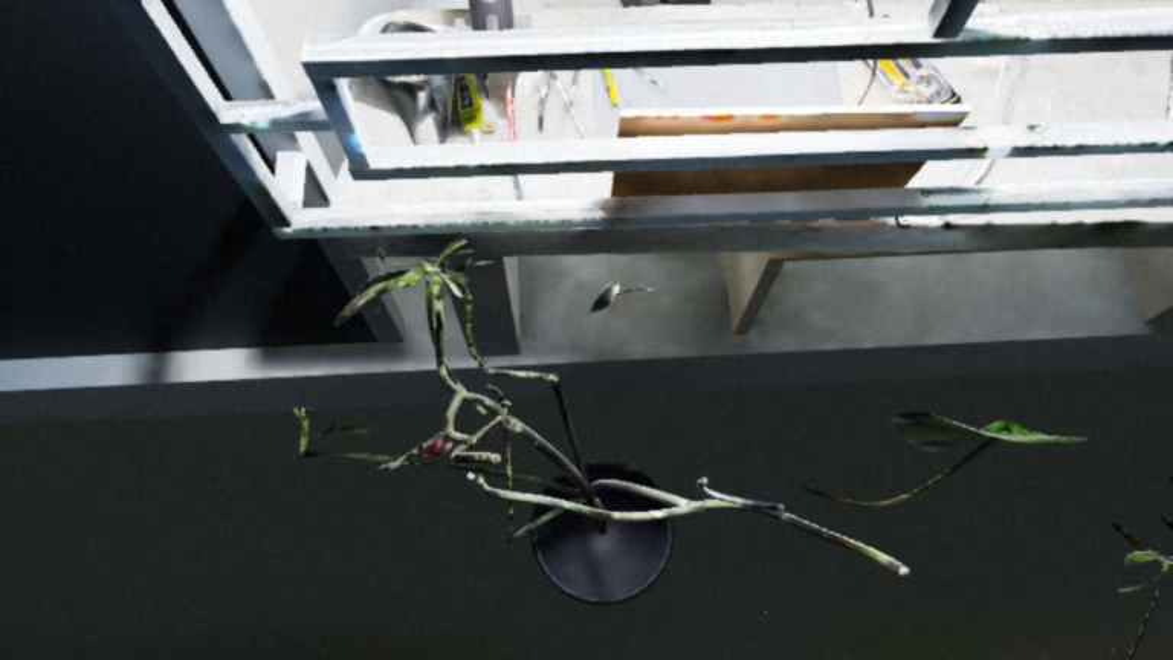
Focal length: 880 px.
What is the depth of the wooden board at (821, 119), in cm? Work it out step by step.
True size ≈ 37.6 cm
Endpoints: (618, 123), (965, 117)
Size in pixels = sqrt((965 - 618)^2 + (123 - 117)^2) = 347 px
Distance = focal length * true size / size in pixels = 880 * 37.6 / 347 = 95.4 cm
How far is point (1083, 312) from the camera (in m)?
1.799
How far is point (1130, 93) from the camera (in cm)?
131.3
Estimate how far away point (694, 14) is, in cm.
135.9
